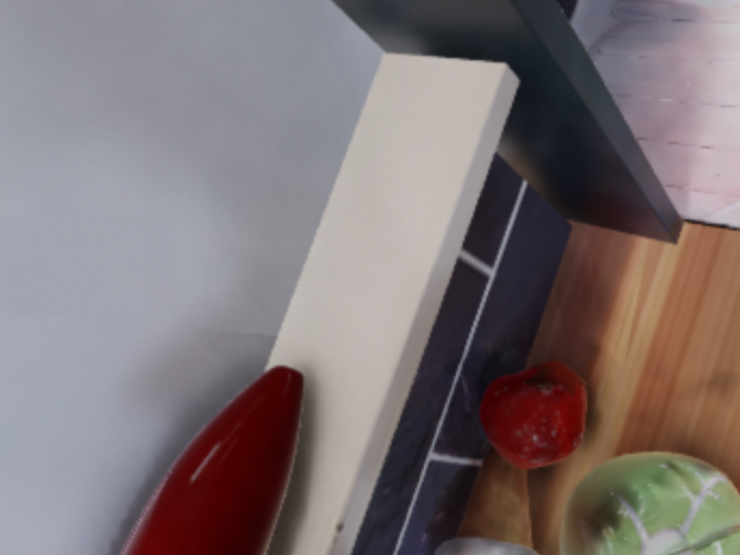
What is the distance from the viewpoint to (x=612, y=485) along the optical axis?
0.698 ft

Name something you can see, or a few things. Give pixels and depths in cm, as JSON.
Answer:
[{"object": "toy ice cream cone", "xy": [497, 517], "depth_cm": 25.6}, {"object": "red toy vegetable", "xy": [521, 409], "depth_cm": 25.0}]

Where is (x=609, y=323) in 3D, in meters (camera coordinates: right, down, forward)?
(0.096, 0.019, 0.280)

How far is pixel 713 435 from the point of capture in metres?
0.244

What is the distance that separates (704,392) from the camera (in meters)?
0.250

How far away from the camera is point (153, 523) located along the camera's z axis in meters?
0.163

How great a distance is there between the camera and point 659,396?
259 millimetres

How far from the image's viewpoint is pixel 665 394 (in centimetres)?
25.8

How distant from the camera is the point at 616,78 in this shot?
0.310 metres

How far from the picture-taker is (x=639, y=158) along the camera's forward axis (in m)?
0.228
